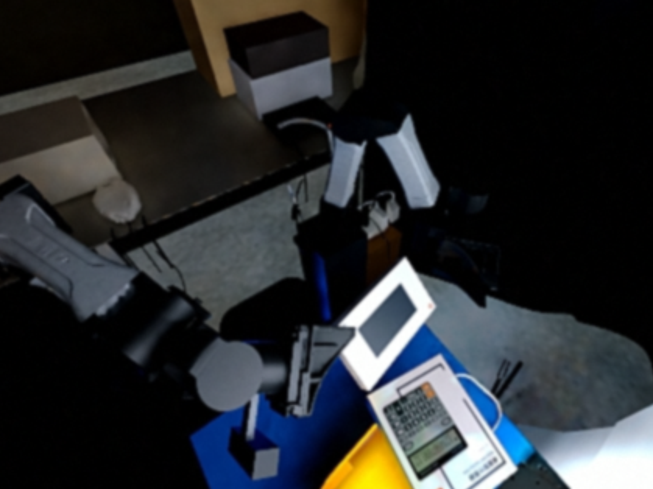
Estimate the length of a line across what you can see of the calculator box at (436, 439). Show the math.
Actual size ≈ 13.9 cm
Opposite edges: (395, 463), (481, 413)
Size in pixels = √((481 - 395)² + (463 - 413)²) = 99 px
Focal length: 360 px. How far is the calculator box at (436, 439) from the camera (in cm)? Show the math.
Distance from the camera = focal length · actual size / size in pixels = 360 · 13.9 / 99 = 50.5 cm
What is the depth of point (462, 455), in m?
0.480
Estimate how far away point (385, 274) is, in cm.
54.2
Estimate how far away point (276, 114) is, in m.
1.228
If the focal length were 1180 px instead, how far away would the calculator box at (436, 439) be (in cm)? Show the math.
Distance from the camera = focal length · actual size / size in pixels = 1180 · 13.9 / 99 = 165.7 cm
